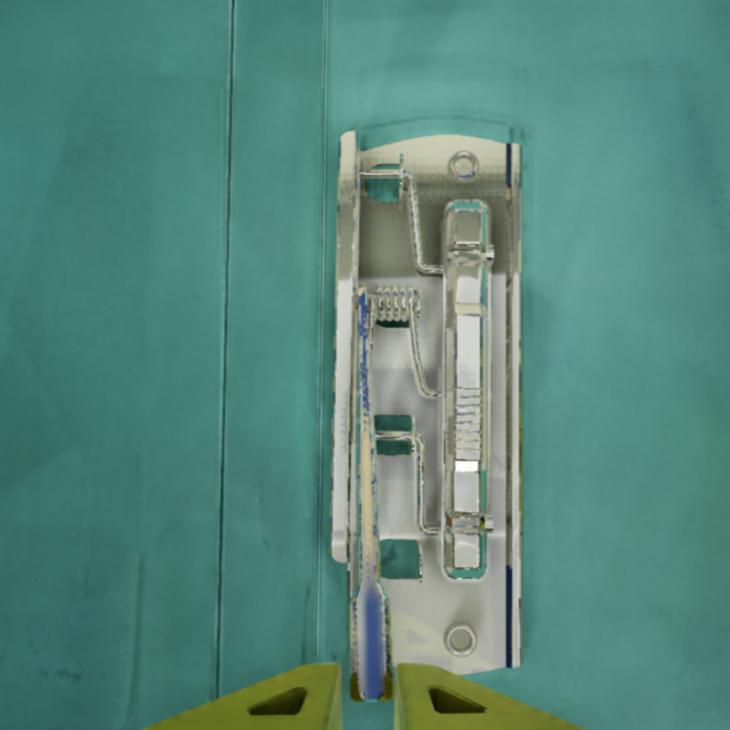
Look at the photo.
Measured from the camera, the spot at 309,272 is 13.1 cm away.
By my estimate, the spot at 256,564 is 12.7 cm from the camera.
From the viewpoint of this photo, the spot at 551,342 is 12.9 cm away.
From the spot at 309,272 to the spot at 551,342 it is 4.8 cm.
The spot at 213,220 has a depth from the camera of 13.1 cm.
